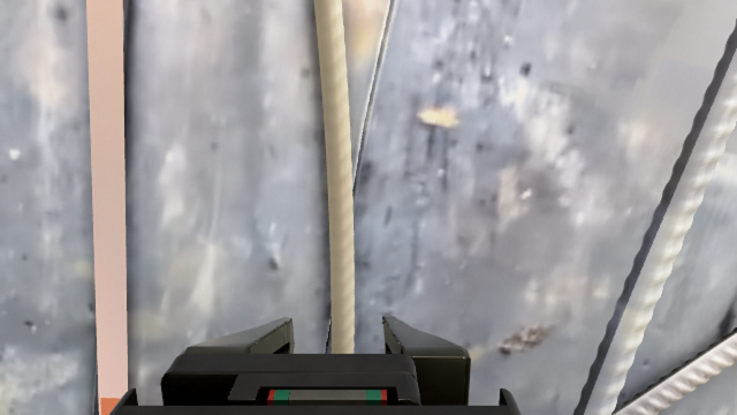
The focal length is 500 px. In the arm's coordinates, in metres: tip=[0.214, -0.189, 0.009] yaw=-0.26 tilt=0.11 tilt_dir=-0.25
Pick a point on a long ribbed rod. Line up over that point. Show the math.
Long ribbed rod: pixel (692, 377)
Spot straight below the gripper: (338, 320)
Error right in the image ≈ 0.183 m
Error up in the image ≈ -0.043 m
Image right, in the arm's axes = (cos(yaw), sin(yaw)) = (cos(-0.26), sin(-0.26)) = (0.966, -0.257)
Image up, in the arm's axes = (-sin(yaw), cos(yaw)) = (0.257, 0.966)
Move = error right · image right + error up · image up = 0.183 · (0.966, -0.257) + (-0.043) · (0.257, 0.966) = (0.166, -0.089) m
Goal = tip + move = (0.214, -0.189) + (0.166, -0.089) = (0.380, -0.278) m
Distance to move = √(0.166² + (-0.089)²) = 0.188 m
Lined up before moving (within 0.02 m)? 0.188 ≥ 0.02, so no
